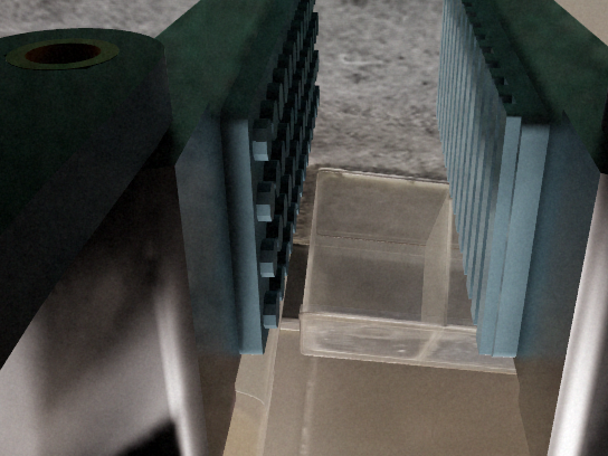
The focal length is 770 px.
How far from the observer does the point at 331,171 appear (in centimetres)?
40.5

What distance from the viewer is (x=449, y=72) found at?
0.10 meters

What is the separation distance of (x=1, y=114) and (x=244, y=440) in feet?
1.01

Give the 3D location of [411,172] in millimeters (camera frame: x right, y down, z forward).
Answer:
(56, -29, 399)

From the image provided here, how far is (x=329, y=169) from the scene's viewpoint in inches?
16.04

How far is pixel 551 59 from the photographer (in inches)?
2.46

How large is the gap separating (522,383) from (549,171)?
0.02 m

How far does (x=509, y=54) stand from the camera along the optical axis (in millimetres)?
67

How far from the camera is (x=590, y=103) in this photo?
5.3cm

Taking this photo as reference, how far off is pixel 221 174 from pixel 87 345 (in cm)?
1.5

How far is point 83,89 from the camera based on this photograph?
1.57 inches

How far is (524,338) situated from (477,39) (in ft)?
0.09

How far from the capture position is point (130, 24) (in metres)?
0.31

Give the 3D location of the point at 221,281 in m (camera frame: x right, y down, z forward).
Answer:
(-0.006, 0.004, 0.057)

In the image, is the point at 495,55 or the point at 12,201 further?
the point at 495,55

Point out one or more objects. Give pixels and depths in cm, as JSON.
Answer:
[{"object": "clear plastic box", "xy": [419, 341], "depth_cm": 41.0}]

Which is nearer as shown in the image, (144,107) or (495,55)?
(144,107)
